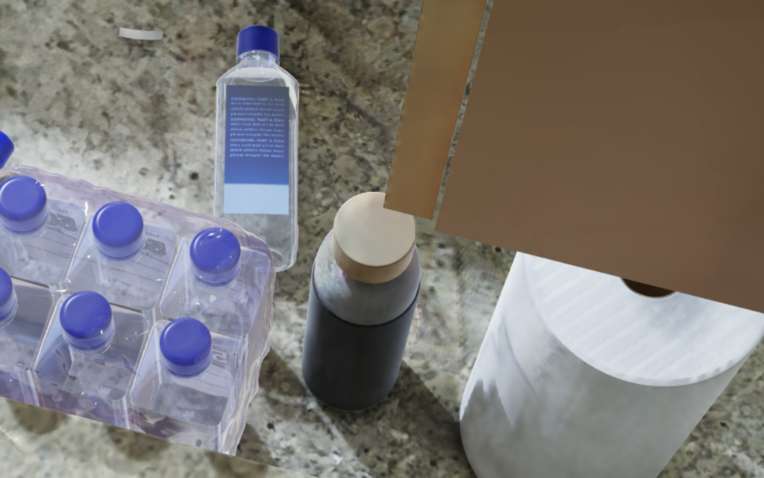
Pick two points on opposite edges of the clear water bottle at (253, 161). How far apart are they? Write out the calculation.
Physical size ~ 5.8 cm
Edges: (214, 161), (297, 161)
Size in the image = 297 - 214 = 83 px
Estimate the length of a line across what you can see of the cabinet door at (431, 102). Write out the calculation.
Physical size ~ 1.9 cm
Edges: (404, 96), (460, 110)
Size in the image = sqrt((460 - 404)**2 + (110 - 96)**2) = 58 px
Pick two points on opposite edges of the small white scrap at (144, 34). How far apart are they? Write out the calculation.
Physical size ~ 3.2 cm
Edges: (119, 32), (161, 36)
Size in the image = sqrt((161 - 119)**2 + (36 - 32)**2) = 42 px
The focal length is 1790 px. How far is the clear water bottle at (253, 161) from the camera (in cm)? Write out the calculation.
Distance = focal length * physical size / size in the image = 1790 * 5.8 / 83 = 125.1 cm
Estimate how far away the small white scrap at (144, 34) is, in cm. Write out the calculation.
Distance = focal length * physical size / size in the image = 1790 * 3.2 / 42 = 136.4 cm
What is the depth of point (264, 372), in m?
1.242
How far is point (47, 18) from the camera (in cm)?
134.6
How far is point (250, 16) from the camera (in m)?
1.361
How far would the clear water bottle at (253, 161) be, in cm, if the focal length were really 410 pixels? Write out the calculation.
Distance = focal length * physical size / size in the image = 410 * 5.8 / 83 = 28.7 cm
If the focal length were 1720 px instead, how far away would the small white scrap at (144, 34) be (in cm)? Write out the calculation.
Distance = focal length * physical size / size in the image = 1720 * 3.2 / 42 = 131.0 cm
